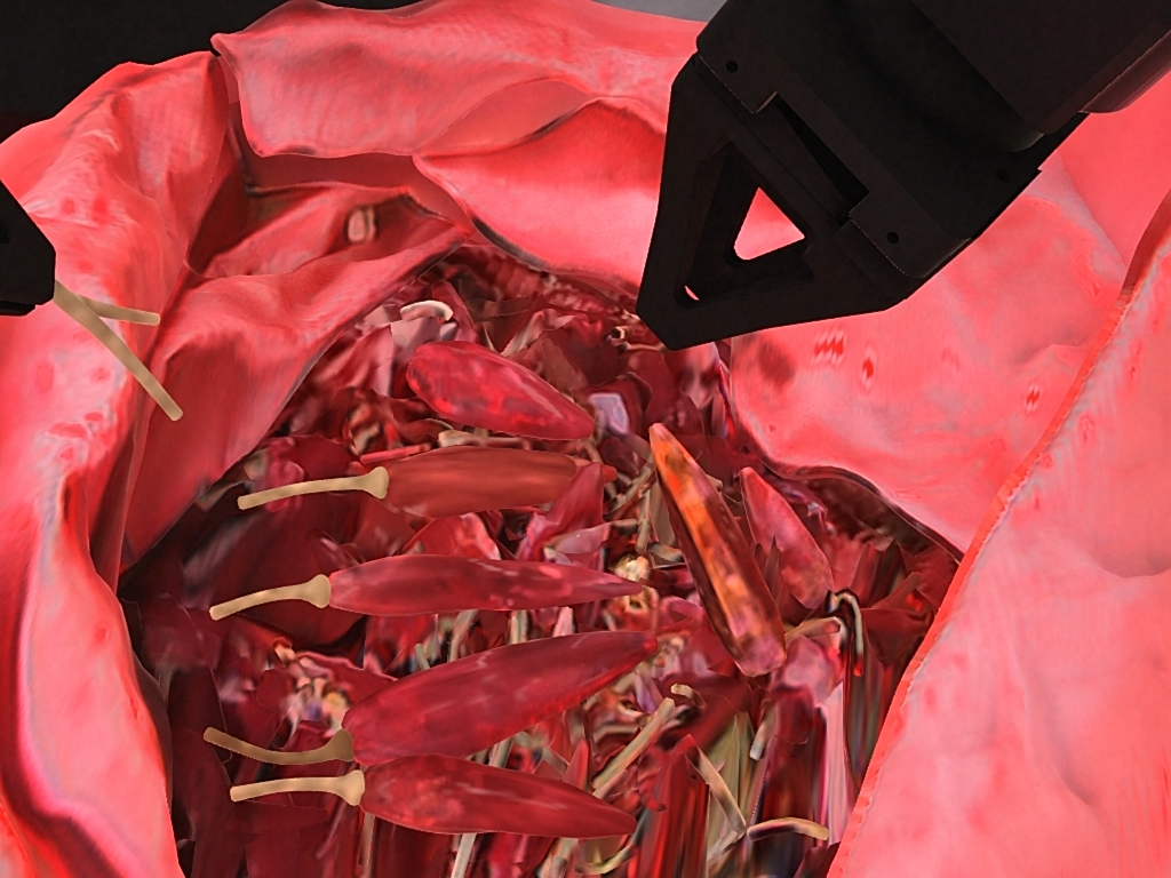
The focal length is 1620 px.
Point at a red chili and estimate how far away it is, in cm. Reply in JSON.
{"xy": [507, 484], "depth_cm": 53.4}
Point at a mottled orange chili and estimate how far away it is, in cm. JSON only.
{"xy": [708, 531], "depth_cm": 53.0}
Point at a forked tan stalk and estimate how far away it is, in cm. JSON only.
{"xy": [66, 298], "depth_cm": 35.2}
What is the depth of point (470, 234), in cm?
58.2
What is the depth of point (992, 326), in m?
0.55
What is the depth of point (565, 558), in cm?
53.9
